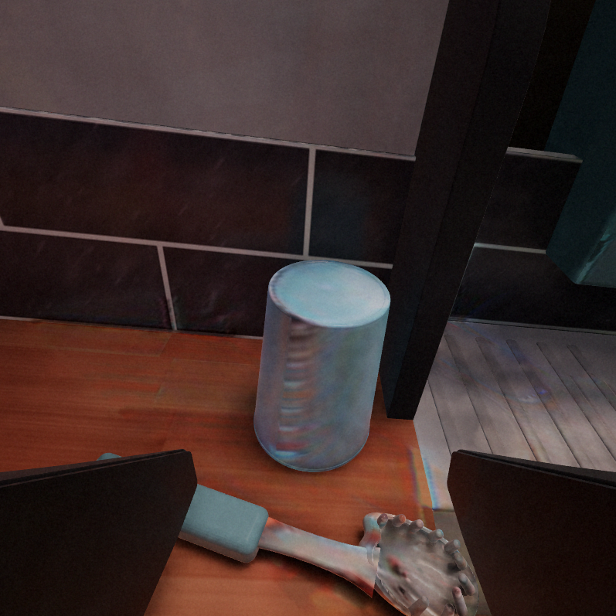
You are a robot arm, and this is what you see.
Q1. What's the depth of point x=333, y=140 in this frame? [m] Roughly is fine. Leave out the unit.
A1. 0.14

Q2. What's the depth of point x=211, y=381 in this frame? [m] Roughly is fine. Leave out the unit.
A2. 0.17

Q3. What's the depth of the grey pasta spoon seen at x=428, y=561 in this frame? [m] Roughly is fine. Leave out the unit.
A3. 0.12

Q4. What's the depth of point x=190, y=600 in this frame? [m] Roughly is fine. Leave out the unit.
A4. 0.11

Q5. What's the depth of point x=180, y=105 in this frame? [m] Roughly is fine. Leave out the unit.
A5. 0.14

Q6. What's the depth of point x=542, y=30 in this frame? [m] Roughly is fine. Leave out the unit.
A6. 0.08

